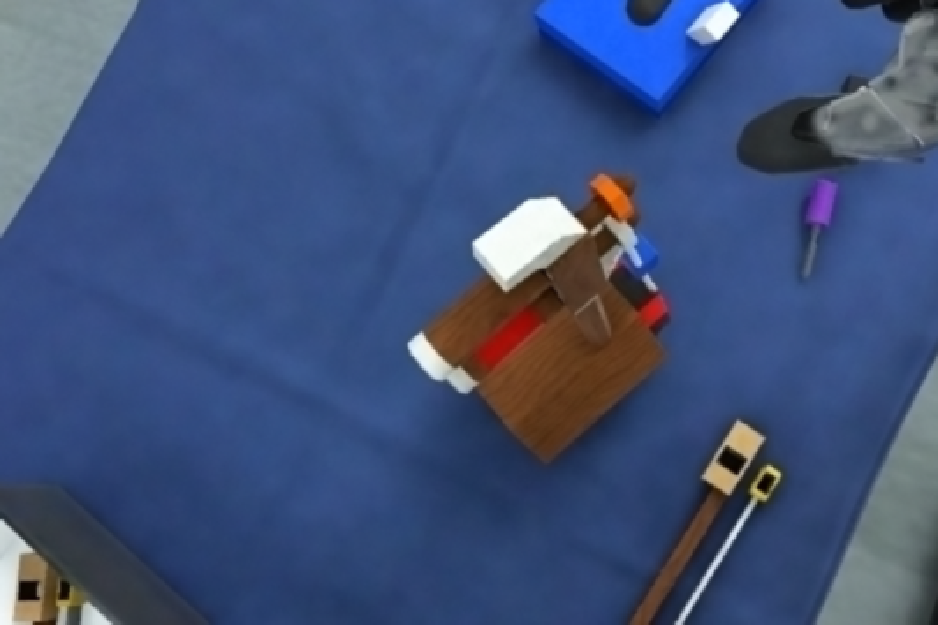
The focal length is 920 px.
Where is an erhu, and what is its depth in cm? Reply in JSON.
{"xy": [595, 368], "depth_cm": 47.4}
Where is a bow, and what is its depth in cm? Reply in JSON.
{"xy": [740, 432], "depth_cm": 51.9}
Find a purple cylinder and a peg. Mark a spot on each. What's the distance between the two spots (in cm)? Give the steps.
Purple cylinder: pixel (824, 194), depth ≈ 54.7 cm
Peg: pixel (460, 323), depth ≈ 30.3 cm
Offset in the image plane ≈ 19.9 cm
Depth offset = 54.7 - 30.3 = 24.4 cm
Total distance = sqrt(offset in the image plane^2 + depth offset^2) = sqrt(19.9^2 + 24.4^2) = 31.5 cm
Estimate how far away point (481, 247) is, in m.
0.279
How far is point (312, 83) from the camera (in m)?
0.623
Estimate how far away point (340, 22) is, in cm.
63.2
